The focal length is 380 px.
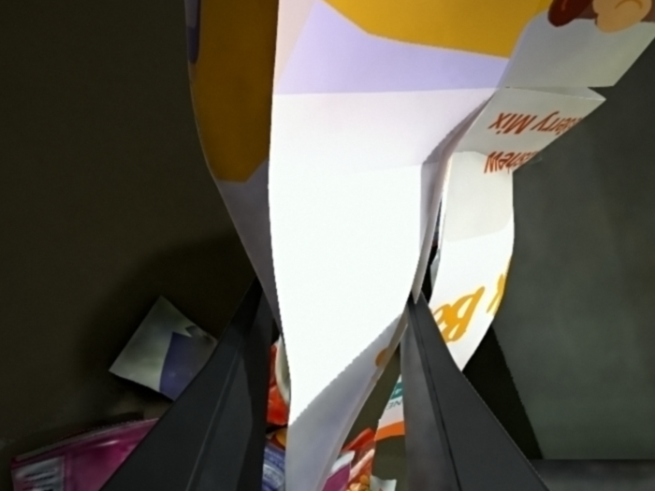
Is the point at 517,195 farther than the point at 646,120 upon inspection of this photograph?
Yes

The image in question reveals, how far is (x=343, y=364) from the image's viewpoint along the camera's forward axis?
0.275ft

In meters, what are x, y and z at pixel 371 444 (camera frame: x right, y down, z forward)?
(0.045, 0.199, 0.371)

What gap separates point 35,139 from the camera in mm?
247

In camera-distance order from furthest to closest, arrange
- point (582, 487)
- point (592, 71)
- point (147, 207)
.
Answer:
point (582, 487)
point (147, 207)
point (592, 71)

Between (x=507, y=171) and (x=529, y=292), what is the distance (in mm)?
603

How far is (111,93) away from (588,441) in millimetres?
921

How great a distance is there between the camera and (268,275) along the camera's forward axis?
6.9 centimetres

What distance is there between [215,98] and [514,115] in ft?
0.214

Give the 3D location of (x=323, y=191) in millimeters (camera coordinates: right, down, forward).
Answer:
(-1, -10, 72)

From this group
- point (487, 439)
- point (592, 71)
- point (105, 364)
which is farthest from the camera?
point (105, 364)

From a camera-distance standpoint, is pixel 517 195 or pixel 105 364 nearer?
pixel 105 364

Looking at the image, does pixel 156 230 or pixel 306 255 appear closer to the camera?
pixel 306 255

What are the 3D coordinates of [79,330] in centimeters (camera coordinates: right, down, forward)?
(-14.8, 5.1, 23.6)

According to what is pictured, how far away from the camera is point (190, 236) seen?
32.0cm

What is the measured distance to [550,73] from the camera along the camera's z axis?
0.080 metres

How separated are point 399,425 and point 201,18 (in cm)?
13.9

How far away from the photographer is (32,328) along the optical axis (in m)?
0.219

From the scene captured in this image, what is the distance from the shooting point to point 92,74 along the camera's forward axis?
0.949ft

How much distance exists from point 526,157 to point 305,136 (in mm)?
71

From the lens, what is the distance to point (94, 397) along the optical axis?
0.233 metres

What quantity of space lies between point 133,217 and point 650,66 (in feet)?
1.935

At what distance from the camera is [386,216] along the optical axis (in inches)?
3.16
